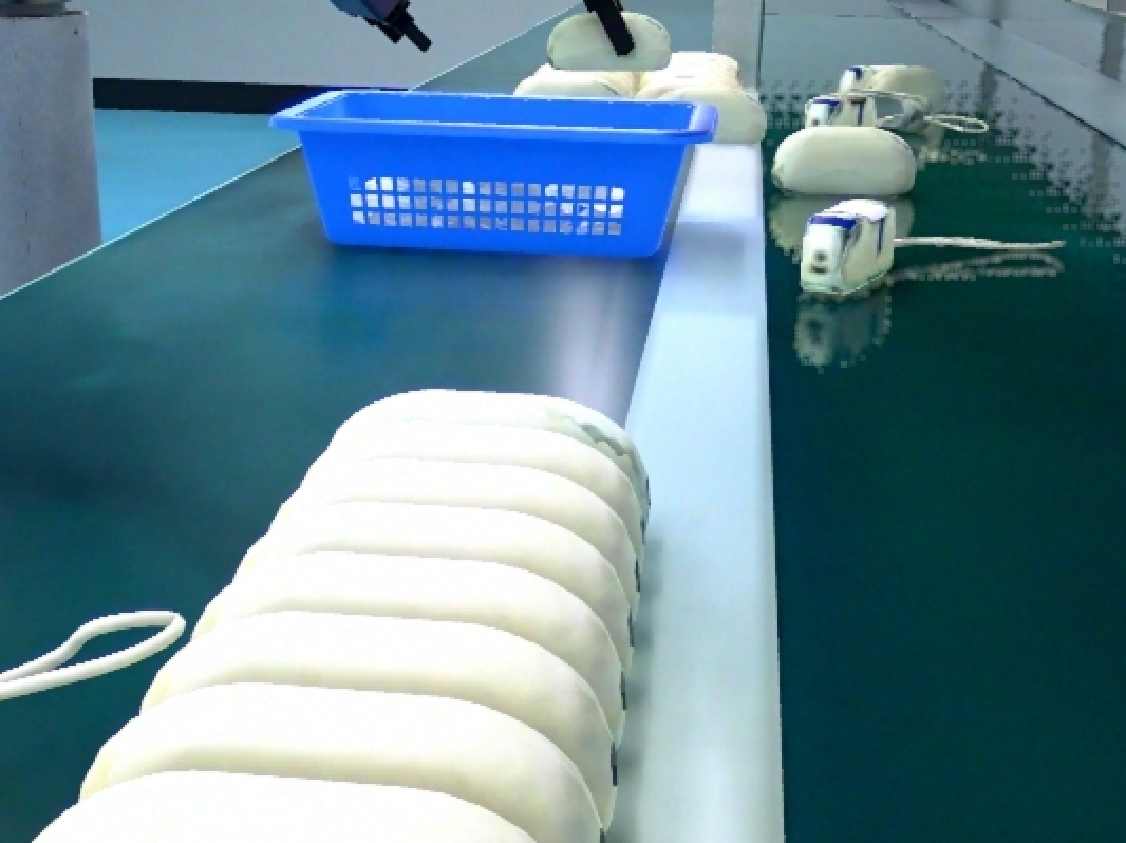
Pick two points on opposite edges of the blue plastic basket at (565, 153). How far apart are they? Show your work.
Real size ≈ 19.5 cm
Opposite edges: (308, 167), (677, 179)
Size in the image = √((677 − 308)² + (179 − 167)²) = 369 px
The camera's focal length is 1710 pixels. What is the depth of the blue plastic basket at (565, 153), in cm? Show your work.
Depth = focal length × real size ÷ size in the image = 1710 × 19.5 ÷ 369 = 90.4 cm
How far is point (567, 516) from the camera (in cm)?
41.0
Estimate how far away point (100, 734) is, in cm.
37.7
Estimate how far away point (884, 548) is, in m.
0.504
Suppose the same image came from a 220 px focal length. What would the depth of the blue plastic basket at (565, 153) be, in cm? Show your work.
Depth = focal length × real size ÷ size in the image = 220 × 19.5 ÷ 369 = 11.6 cm
